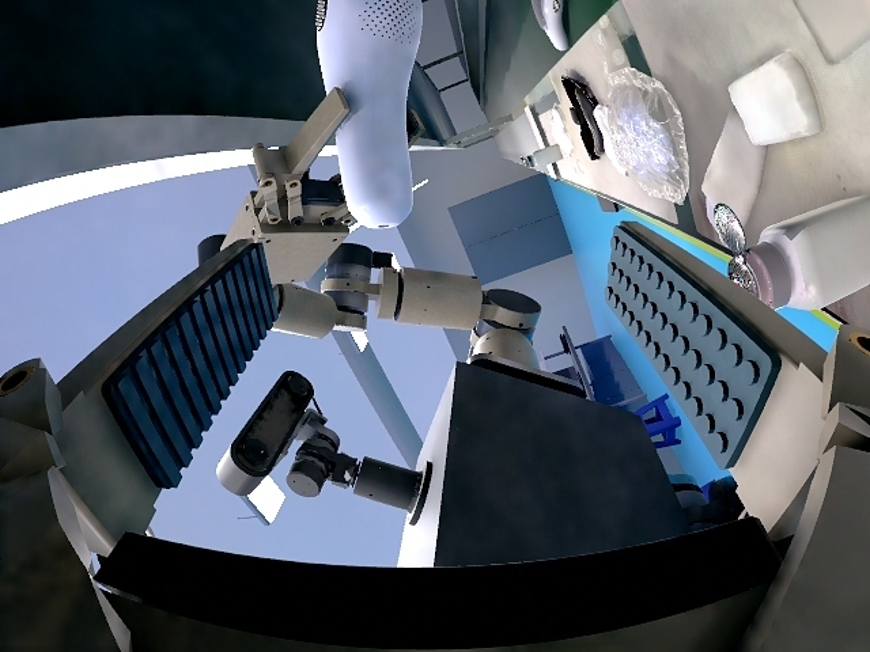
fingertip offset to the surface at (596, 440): 17.9 centimeters to the right, 29.0 centimeters down, 21.6 centimeters forward
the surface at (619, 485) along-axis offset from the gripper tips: 14.8 centimeters
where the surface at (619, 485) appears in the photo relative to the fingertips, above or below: below
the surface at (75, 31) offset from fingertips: 28.2 centimeters to the left, 14.6 centimeters up, 17.0 centimeters forward
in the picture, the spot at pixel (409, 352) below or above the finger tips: below
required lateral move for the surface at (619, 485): right
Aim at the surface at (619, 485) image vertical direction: down
